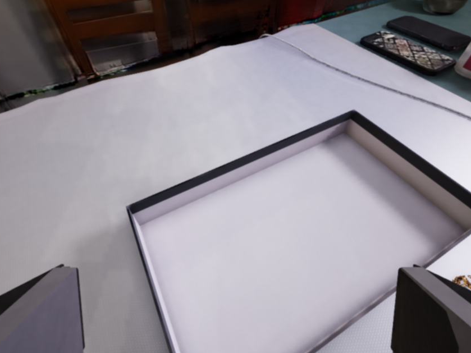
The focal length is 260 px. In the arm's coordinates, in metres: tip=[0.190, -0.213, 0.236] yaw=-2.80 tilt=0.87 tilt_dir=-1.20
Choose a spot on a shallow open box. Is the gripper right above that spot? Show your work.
Shallow open box: pixel (282, 241)
Spot straight below the gripper: (235, 338)
Offset right in the picture ≈ 0.051 m
Offset up in the picture ≈ 0.083 m
Picture right, in the arm's axes = (cos(yaw), sin(yaw)) = (cos(-2.80), sin(-2.80)) = (-0.942, -0.335)
Picture up, in the arm's axes = (-sin(yaw), cos(yaw)) = (0.335, -0.942)
Move = offset right * picture right + offset up * picture up = 0.051 * (-0.942, -0.335) + 0.083 * (0.335, -0.942) = (-0.020, -0.095) m
Target = tip + move = (0.190, -0.213) + (-0.020, -0.095) = (0.170, -0.308) m
Length of the move = sqrt((-0.020)^2 + (-0.095)^2) = 0.097 m
Lined up (within 0.02 m)? 0.097 >= 0.02, so no
